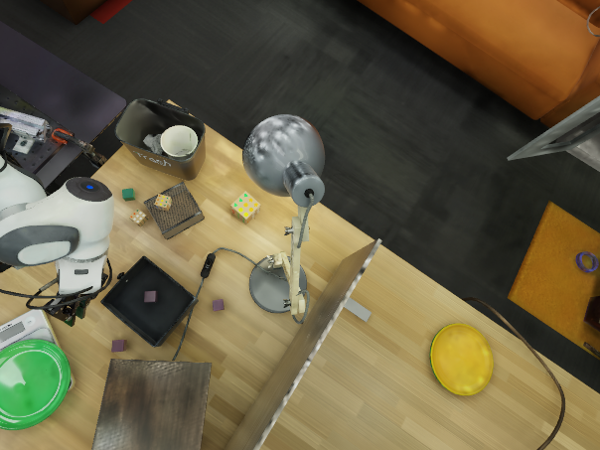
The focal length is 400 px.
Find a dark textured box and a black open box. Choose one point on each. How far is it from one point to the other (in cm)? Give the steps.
Dark textured box: at (178, 214), depth ≈ 99.8 cm
Black open box: at (164, 318), depth ≈ 96.0 cm
Gap across the image ≈ 24.9 cm
Depth gap = 99.8 - 96.0 = 3.8 cm
Distance = √(gap across the image² + depth gap²) = √(24.9² + 3.8²) = 25.2 cm
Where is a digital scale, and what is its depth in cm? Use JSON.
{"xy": [18, 329], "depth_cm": 89.5}
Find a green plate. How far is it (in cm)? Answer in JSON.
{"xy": [28, 400], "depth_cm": 84.2}
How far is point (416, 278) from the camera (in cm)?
111.4
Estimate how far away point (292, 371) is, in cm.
77.1
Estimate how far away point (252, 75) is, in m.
2.073
